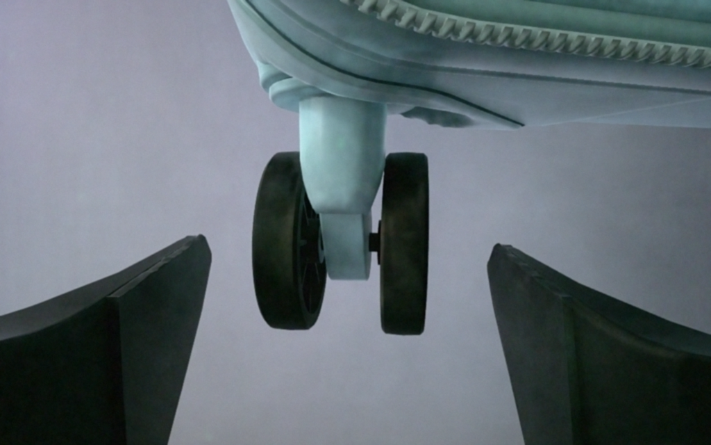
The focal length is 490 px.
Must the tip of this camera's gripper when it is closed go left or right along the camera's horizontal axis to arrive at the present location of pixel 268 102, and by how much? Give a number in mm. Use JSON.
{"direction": "left", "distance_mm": 64}

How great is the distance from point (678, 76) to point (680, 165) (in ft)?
1.252

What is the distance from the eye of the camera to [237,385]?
405 millimetres

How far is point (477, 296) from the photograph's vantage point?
39.4 centimetres

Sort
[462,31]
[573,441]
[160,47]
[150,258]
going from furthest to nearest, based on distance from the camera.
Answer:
[160,47]
[150,258]
[573,441]
[462,31]

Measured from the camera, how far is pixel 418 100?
99 millimetres

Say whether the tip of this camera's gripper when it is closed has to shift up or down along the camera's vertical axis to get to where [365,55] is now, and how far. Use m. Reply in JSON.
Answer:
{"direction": "up", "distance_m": 0.025}

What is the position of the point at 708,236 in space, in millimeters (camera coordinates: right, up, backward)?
(276, -11, -387)

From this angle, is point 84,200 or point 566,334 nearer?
point 566,334

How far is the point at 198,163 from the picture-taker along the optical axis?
0.380m

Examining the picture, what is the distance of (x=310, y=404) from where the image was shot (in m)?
0.407

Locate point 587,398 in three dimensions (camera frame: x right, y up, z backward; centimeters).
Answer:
(4.5, -3.4, -9.6)

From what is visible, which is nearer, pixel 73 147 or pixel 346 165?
pixel 346 165

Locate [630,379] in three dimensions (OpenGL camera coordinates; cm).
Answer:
(4.5, -2.6, -8.1)

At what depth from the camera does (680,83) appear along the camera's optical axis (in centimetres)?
6.5

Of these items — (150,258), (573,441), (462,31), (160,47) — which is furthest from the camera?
(160,47)

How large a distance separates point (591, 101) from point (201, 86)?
32.7 centimetres

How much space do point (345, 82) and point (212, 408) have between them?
15.07 inches

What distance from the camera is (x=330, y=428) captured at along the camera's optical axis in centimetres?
40.9

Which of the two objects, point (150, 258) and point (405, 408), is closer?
point (150, 258)

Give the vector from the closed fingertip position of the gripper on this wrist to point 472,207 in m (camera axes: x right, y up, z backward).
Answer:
(0.093, 0.015, -0.241)

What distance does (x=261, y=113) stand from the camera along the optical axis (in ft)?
1.231

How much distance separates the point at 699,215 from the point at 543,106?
0.355 meters

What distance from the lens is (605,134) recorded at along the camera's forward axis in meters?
0.376

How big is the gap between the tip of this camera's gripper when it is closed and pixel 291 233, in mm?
21

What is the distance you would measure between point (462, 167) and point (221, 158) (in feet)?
0.609

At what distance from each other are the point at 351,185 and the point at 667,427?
0.259 feet
